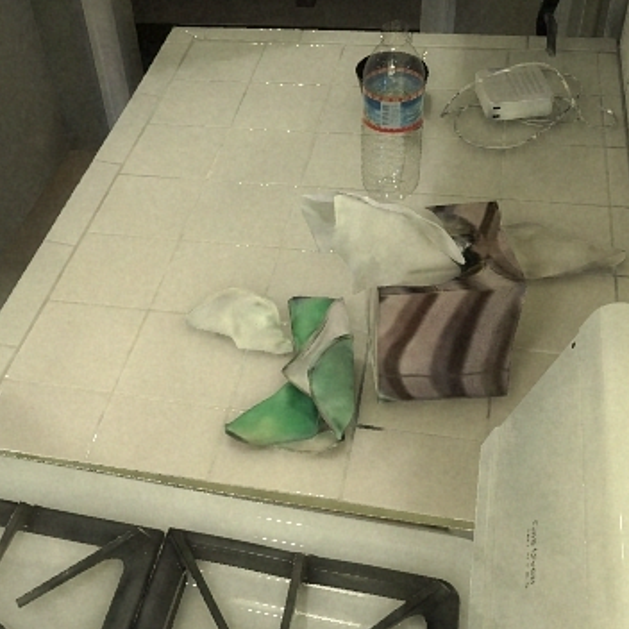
> how much behind the crumpled white sheet at pixel (424,245) is the crumpled white cloth at pixel (226,310)
6.5 in
> Compare the clear plastic water bottle at pixel (394,79) with the striped box at pixel (440,322): which one is closer to the camera?
the striped box
> Which of these two is further from the camera: point (49,520), point (531,25)?
point (531,25)
> Depth-wise, which is further back, point (451,452) or point (542,11)?
point (542,11)
> Report the point-to-point distance between the crumpled white sheet at pixel (424,245) and the clear plastic water bottle at pixel (394,79).
10.6 in
> Which object, point (113,544) or point (99,361), has more distance to the camera?
point (99,361)
